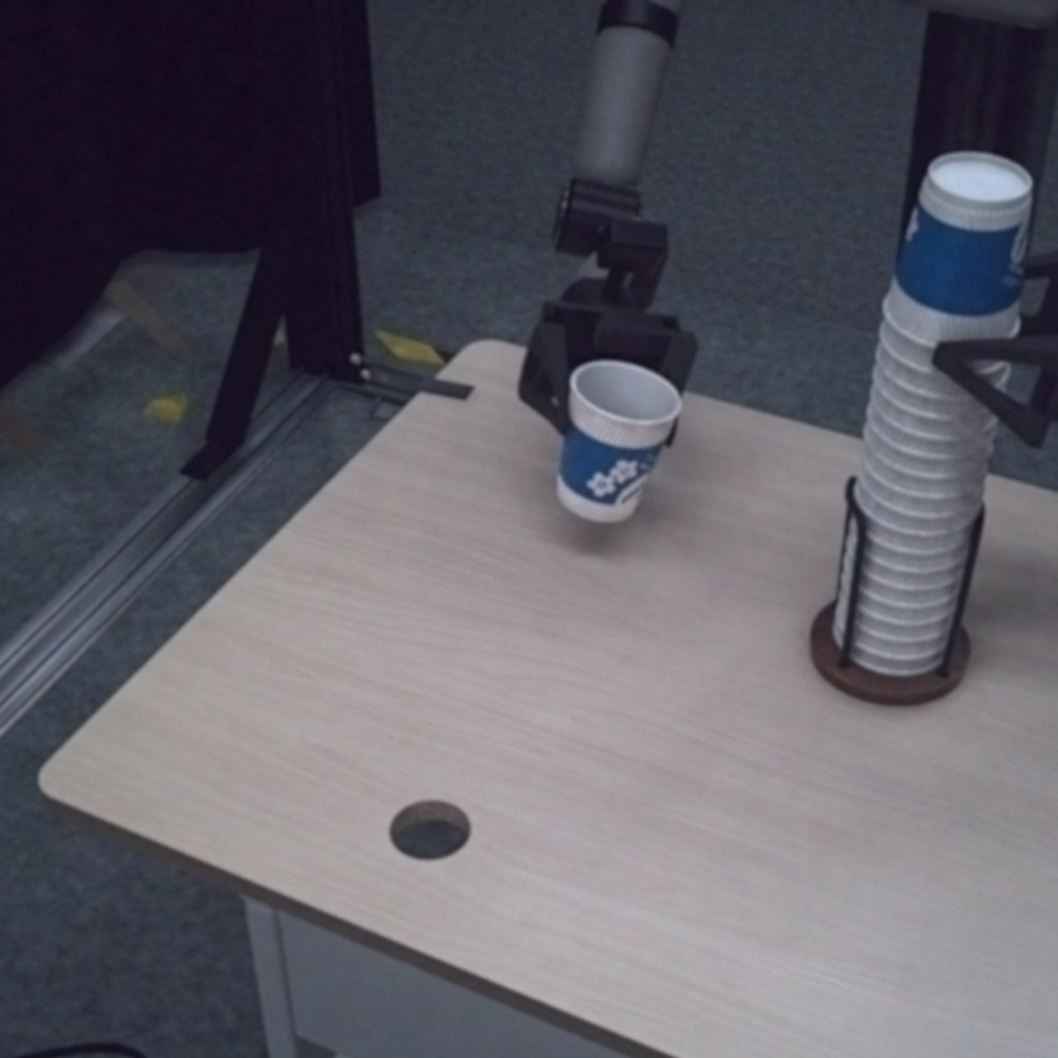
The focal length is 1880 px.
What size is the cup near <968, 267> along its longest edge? ~106mm
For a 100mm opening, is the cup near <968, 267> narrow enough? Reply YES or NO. YES
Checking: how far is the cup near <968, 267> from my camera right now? ~1042mm
